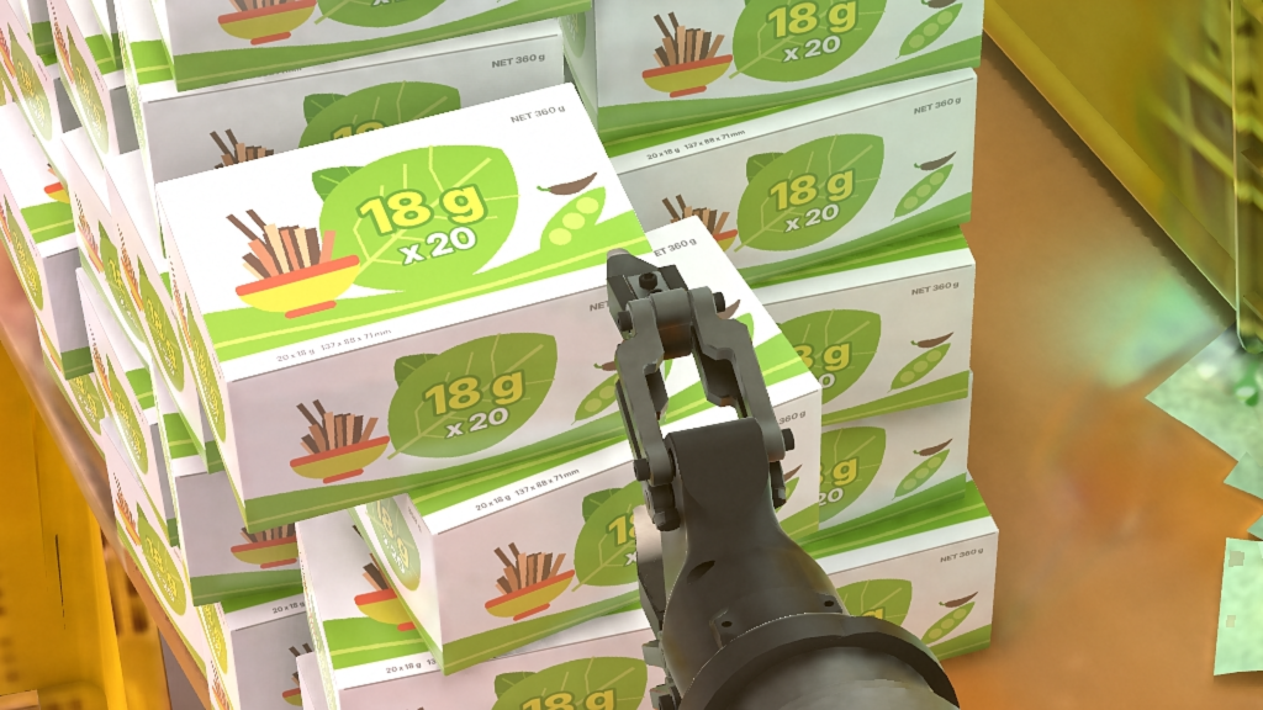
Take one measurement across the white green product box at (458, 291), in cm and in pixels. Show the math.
Real span: about 15.0 cm
Edge pixels: (187, 363), (648, 241)
Apparent span = sqrt((648 - 187)^2 + (363 - 241)^2) = 477 px
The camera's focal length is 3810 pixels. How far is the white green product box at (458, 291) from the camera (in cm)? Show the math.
Distance = focal length * real span / apparent span = 3810 * 15.0 / 477 = 119.8 cm
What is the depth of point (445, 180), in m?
1.204
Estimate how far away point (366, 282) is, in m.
1.174
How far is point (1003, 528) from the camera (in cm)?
157.5
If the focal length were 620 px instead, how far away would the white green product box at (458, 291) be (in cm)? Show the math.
Distance = focal length * real span / apparent span = 620 * 15.0 / 477 = 19.5 cm
